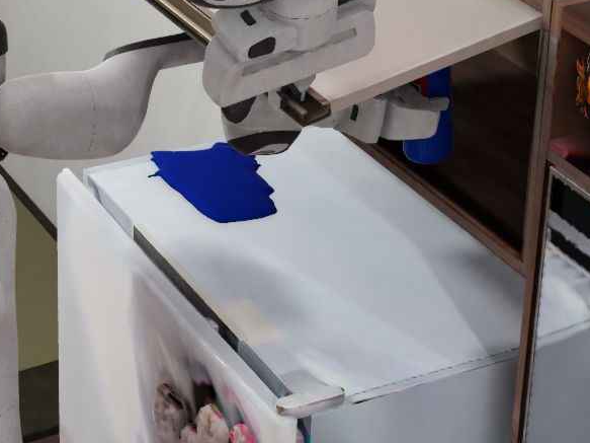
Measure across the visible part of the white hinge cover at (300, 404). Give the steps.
Physical size ≈ 9.3 cm
Edges: (275, 410), (345, 395)
Size in the image = √((345 − 275)² + (410 − 395)²) = 72 px
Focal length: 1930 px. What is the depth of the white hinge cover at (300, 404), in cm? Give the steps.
Depth = focal length × physical size ÷ size in the image = 1930 × 9.3 ÷ 72 = 249.3 cm
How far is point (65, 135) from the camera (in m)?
2.346
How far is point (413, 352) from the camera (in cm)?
253.8
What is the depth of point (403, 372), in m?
2.495
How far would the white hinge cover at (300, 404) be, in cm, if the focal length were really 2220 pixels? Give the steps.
Depth = focal length × physical size ÷ size in the image = 2220 × 9.3 ÷ 72 = 286.8 cm
